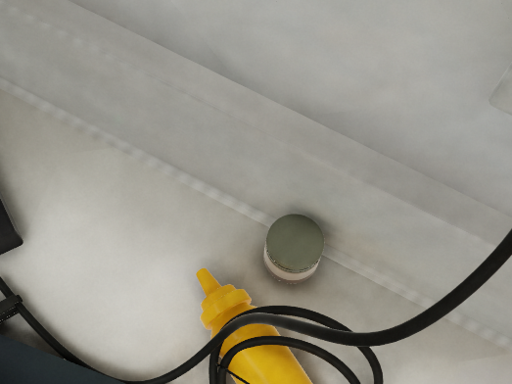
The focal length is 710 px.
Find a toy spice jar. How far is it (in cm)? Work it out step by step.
Location: (285, 238)
Edge pixels: (281, 281), (304, 215)
Size in pixels = sqrt((304 - 281)^2 + (281 - 215)^2) = 70 px
Real size: about 4.4 cm
Depth = focal length * real size / size in pixels = 710 * 4.4 / 70 = 44.6 cm
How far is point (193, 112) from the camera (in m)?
0.388
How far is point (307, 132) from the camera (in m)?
0.369
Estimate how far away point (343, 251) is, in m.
0.450
